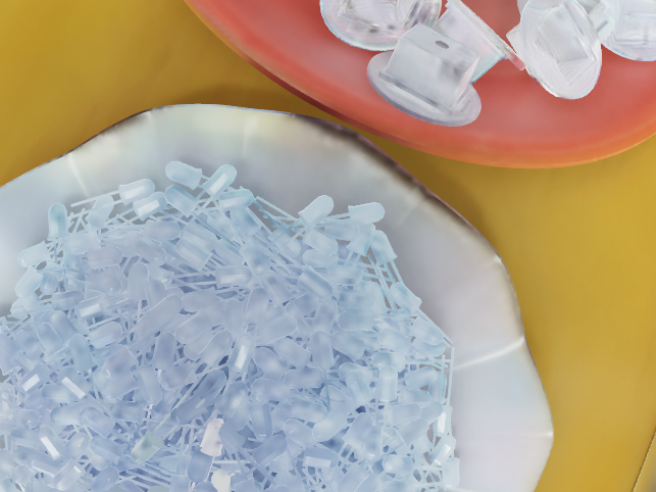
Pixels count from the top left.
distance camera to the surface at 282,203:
14 centimeters
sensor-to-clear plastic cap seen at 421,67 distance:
14 centimeters
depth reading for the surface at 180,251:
13 centimeters
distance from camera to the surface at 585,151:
14 centimeters
